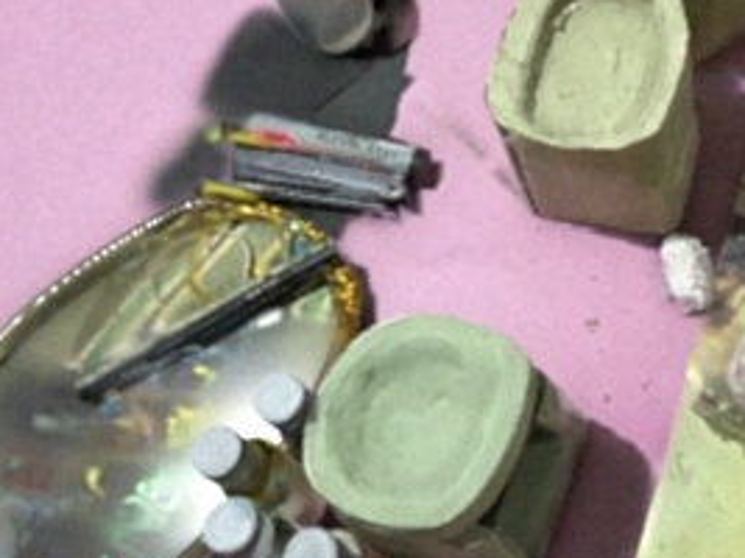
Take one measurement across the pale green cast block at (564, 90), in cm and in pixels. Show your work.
Actual size ≈ 9.4 cm
Edges: (488, 83), (694, 104)
Size in pixels = √((694 − 488)² + (104 − 83)²) = 207 px
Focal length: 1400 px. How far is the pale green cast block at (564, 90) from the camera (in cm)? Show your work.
Distance = focal length × actual size / size in pixels = 1400 × 9.4 / 207 = 63.6 cm
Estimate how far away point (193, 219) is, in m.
0.678
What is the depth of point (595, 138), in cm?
57.5
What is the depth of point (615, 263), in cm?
64.5
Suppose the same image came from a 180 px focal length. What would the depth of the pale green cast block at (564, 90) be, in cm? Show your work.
Distance = focal length × actual size / size in pixels = 180 × 9.4 / 207 = 8.2 cm
